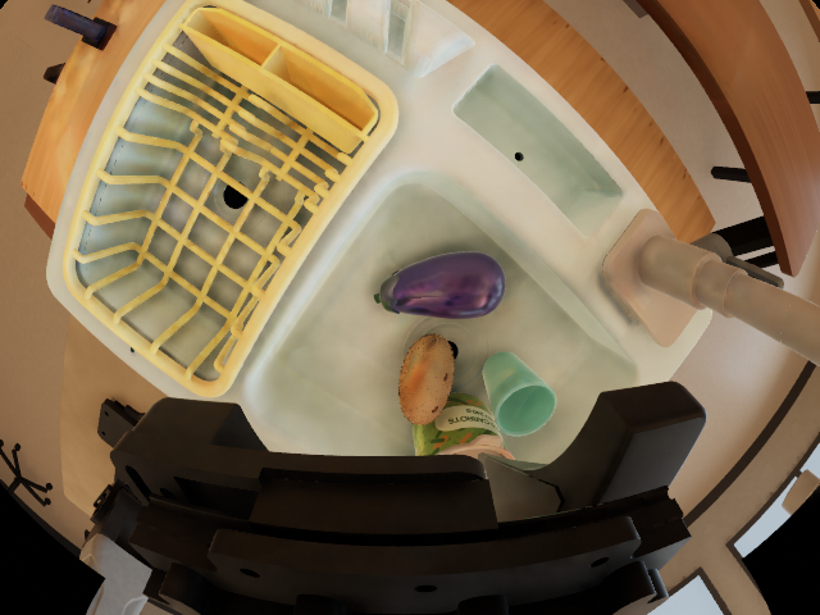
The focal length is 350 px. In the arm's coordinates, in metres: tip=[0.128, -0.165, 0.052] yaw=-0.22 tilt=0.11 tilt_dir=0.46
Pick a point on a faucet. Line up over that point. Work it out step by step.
Faucet: pixel (639, 300)
Going straight down, the gripper lands at: (412, 407)
Error right in the picture ~ 0.129 m
Error up in the picture ~ 0.064 m
Picture right, in the arm's axes = (cos(yaw), sin(yaw)) = (cos(-0.22), sin(-0.22)) = (0.976, -0.218)
Picture up, in the arm's axes = (-sin(yaw), cos(yaw)) = (0.218, 0.976)
Move = error right * picture right + error up * picture up = 0.129 * (0.976, -0.218) + 0.064 * (0.218, 0.976) = (0.140, 0.034) m
New position = tip + move = (0.128, -0.165) + (0.140, 0.034) = (0.268, -0.131) m
Distance to move = sqrt(0.140**2 + 0.034**2) = 0.144 m
Lined up to begin with (within 0.02 m)? 0.144 >= 0.02, so no
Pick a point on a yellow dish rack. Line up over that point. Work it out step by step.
Yellow dish rack: pixel (320, 83)
Going straight down, the gripper lands at: (412, 407)
Error right in the picture ~ -0.036 m
Error up in the picture ~ 0.173 m
Picture right, in the arm's axes = (cos(yaw), sin(yaw)) = (cos(-0.22), sin(-0.22)) = (0.976, -0.218)
Picture up, in the arm's axes = (-sin(yaw), cos(yaw)) = (0.218, 0.976)
Move = error right * picture right + error up * picture up = -0.036 * (0.976, -0.218) + 0.173 * (0.218, 0.976) = (0.003, 0.177) m
New position = tip + move = (0.128, -0.165) + (0.003, 0.177) = (0.131, 0.012) m
Distance to move = sqrt(0.003**2 + 0.177**2) = 0.177 m
Lined up to begin with (within 0.02 m)? 0.177 >= 0.02, so no
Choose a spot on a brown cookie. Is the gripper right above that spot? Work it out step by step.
Brown cookie: pixel (417, 381)
Going straight down, the gripper lands at: (412, 407)
Error right in the picture ~ 0.004 m
Error up in the picture ~ 0.016 m
Picture right, in the arm's axes = (cos(yaw), sin(yaw)) = (cos(-0.22), sin(-0.22)) = (0.976, -0.218)
Picture up, in the arm's axes = (-sin(yaw), cos(yaw)) = (0.218, 0.976)
Move = error right * picture right + error up * picture up = 0.004 * (0.976, -0.218) + 0.016 * (0.218, 0.976) = (0.007, 0.015) m
New position = tip + move = (0.128, -0.165) + (0.007, 0.015) = (0.135, -0.150) m
Distance to move = sqrt(0.007**2 + 0.015**2) = 0.017 m
Lined up (within 0.02 m)? 0.017 < 0.02, so yes
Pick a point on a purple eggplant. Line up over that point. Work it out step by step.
Purple eggplant: pixel (434, 281)
Going straight down, the gripper lands at: (412, 407)
Error right in the picture ~ 0.016 m
Error up in the picture ~ 0.070 m
Picture right, in the arm's axes = (cos(yaw), sin(yaw)) = (cos(-0.22), sin(-0.22)) = (0.976, -0.218)
Picture up, in the arm's axes = (-sin(yaw), cos(yaw)) = (0.218, 0.976)
Move = error right * picture right + error up * picture up = 0.016 * (0.976, -0.218) + 0.070 * (0.218, 0.976) = (0.031, 0.065) m
New position = tip + move = (0.128, -0.165) + (0.031, 0.065) = (0.159, -0.100) m
Distance to move = sqrt(0.031**2 + 0.065**2) = 0.072 m
Lined up to begin with (within 0.02 m)? 0.072 >= 0.02, so no
